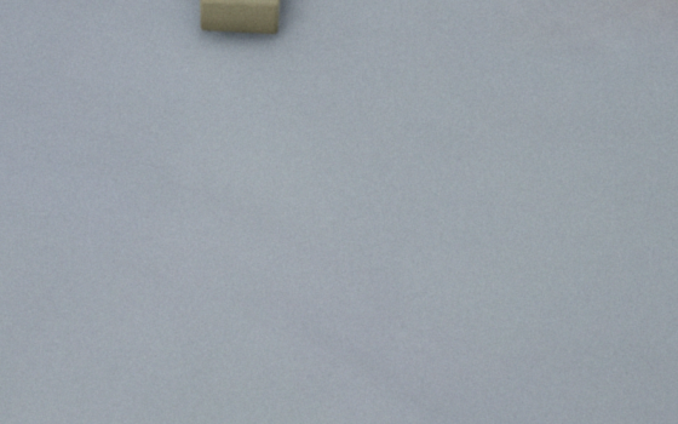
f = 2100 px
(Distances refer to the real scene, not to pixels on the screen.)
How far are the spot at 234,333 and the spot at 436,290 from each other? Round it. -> approximately 0.06 m
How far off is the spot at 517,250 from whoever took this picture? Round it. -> approximately 0.63 m
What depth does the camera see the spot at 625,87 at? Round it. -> approximately 0.67 m
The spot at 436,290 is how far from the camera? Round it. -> approximately 0.62 m
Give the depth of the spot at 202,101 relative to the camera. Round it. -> approximately 0.66 m
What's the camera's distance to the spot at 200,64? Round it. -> approximately 0.67 m
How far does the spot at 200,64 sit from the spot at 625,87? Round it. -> approximately 0.14 m
